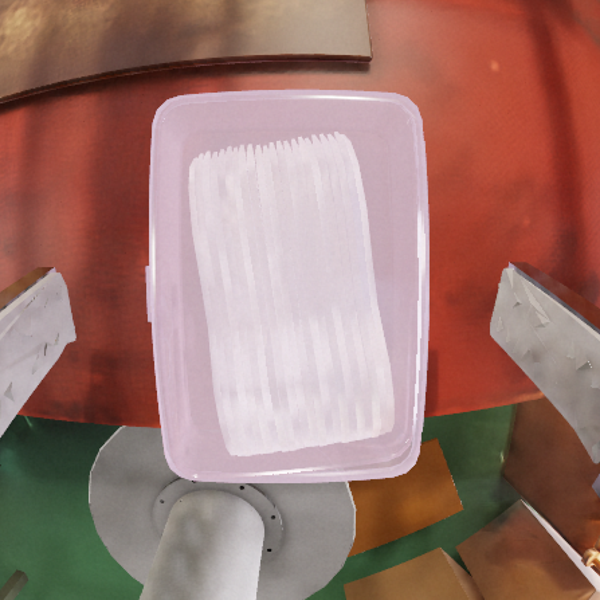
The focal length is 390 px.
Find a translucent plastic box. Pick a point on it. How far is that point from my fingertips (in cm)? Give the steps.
Where the fingertips would meet: pixel (281, 306), depth: about 7.0 cm
Translucent plastic box: pixel (235, 259), depth: about 7.7 cm
Ahead = object depth - fingertip depth = 7.7 - 7.0 = 0.7 cm
Right of the fingertips: about -0.9 cm
Down from the fingertips: about -0.9 cm
Total distance = sqrt(ahead^2 + right^2 + down^2) = sqrt(0.7^2 + (-0.9)^2 + (-0.9)^2) = 1.5 cm
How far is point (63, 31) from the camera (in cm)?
9.4
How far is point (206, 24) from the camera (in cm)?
9.6
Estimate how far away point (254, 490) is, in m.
0.630
